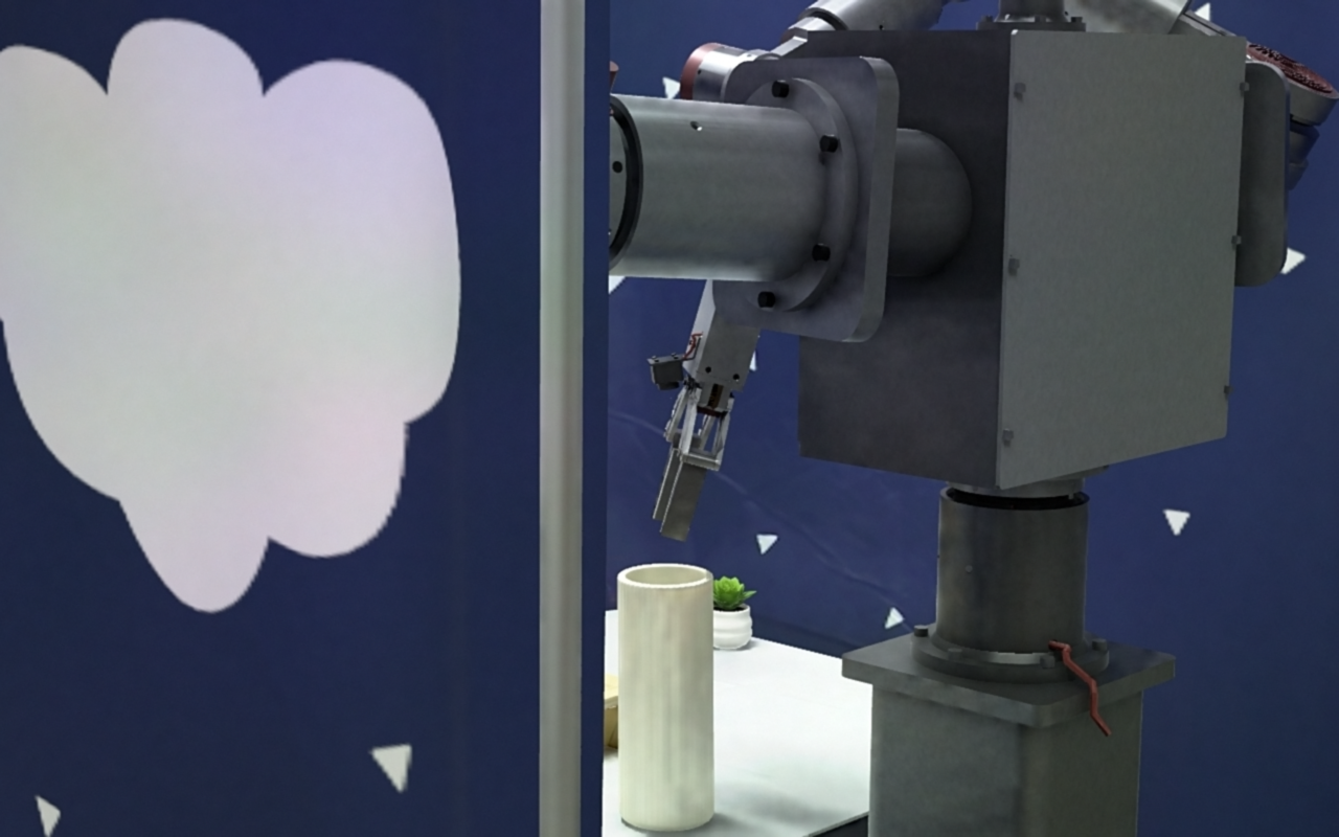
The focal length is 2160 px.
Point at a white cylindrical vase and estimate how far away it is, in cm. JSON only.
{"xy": [663, 708], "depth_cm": 170.8}
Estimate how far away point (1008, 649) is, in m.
1.44
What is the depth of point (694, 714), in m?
1.72
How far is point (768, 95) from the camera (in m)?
1.29
